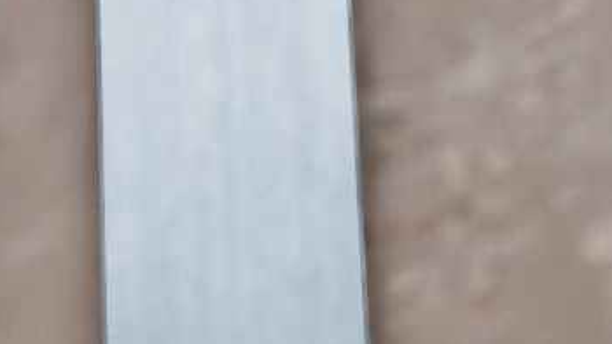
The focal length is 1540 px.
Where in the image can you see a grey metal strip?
(224, 313)

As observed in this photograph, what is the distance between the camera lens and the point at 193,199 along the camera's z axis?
0.14 meters

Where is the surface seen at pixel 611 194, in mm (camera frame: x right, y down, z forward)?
(28, 2, 144)

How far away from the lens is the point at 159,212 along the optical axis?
140 mm

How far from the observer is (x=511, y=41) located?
0.483 feet

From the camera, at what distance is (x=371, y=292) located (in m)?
0.14

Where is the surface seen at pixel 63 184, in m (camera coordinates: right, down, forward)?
(-0.023, 0.001, 0.145)

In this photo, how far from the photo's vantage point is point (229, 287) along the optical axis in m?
0.14

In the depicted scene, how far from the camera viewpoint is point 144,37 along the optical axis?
0.471ft

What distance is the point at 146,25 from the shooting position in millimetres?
144

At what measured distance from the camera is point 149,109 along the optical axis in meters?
0.14
